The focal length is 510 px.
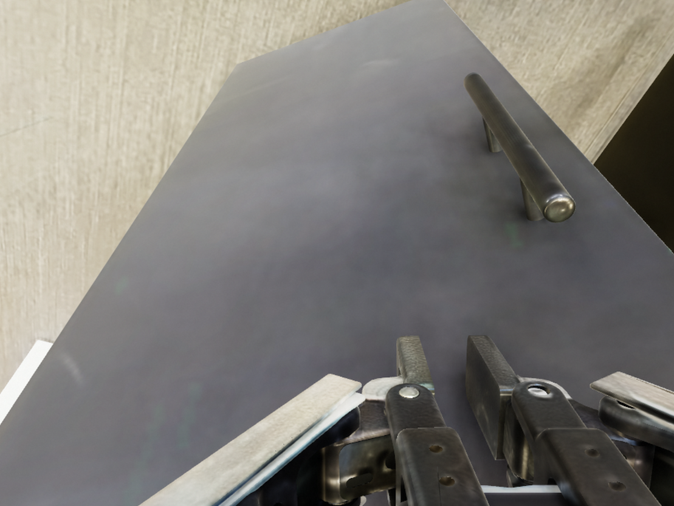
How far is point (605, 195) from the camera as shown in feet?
0.76

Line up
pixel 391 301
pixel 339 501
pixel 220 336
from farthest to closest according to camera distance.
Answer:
1. pixel 220 336
2. pixel 391 301
3. pixel 339 501

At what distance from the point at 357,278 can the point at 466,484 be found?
16.2 centimetres

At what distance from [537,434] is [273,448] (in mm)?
54

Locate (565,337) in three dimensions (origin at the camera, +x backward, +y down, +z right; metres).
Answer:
(-0.176, 0.029, 0.080)

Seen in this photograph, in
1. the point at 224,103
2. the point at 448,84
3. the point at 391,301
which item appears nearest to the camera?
the point at 391,301

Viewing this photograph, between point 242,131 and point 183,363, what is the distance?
304mm

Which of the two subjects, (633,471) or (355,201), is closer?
(633,471)

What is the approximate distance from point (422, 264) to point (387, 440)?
128mm

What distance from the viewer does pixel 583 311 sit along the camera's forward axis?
0.598 ft

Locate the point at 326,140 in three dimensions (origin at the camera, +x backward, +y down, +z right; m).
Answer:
(-0.397, -0.088, -0.008)

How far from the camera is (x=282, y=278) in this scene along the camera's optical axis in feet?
0.86

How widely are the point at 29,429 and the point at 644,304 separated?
0.26 metres

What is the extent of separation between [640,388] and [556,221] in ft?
0.28

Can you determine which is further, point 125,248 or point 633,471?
point 125,248

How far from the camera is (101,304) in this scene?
1.005 feet

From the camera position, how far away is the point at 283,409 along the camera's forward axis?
0.11 meters

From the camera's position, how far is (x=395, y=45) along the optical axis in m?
0.55

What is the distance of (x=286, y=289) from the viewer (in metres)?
0.25

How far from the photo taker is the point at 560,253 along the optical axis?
0.21 metres

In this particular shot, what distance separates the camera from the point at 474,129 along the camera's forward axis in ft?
1.07

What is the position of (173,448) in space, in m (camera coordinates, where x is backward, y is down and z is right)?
(-0.195, 0.075, -0.063)
